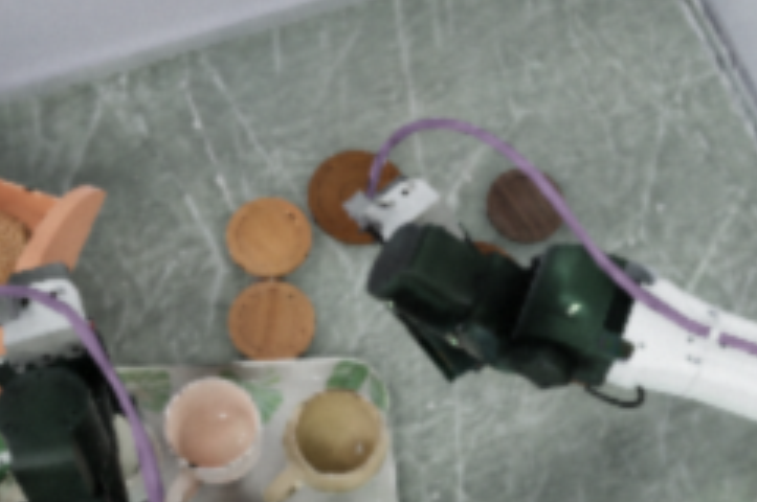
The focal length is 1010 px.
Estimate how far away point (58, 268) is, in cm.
65.9
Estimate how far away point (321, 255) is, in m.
1.090
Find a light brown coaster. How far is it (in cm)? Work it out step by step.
Location: (262, 243)
Endpoints: (226, 238), (310, 238)
Apparent size = 310 - 226 = 84 px
True size ≈ 9.0 cm
Depth = focal length · true size / apparent size = 1010 · 9.0 / 84 = 108.2 cm
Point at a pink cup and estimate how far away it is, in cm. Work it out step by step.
Location: (224, 415)
Endpoints: (212, 377), (212, 483)
Apparent size = 483 - 377 = 106 px
True size ≈ 9.9 cm
Depth = focal length · true size / apparent size = 1010 · 9.9 / 106 = 94.3 cm
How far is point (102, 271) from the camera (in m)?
1.060
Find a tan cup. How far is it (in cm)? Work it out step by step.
Location: (350, 428)
Endpoints: (283, 439), (379, 471)
Apparent size = √((379 - 283)² + (471 - 439)²) = 101 px
True size ≈ 9.6 cm
Depth = focal length · true size / apparent size = 1010 · 9.6 / 101 = 96.0 cm
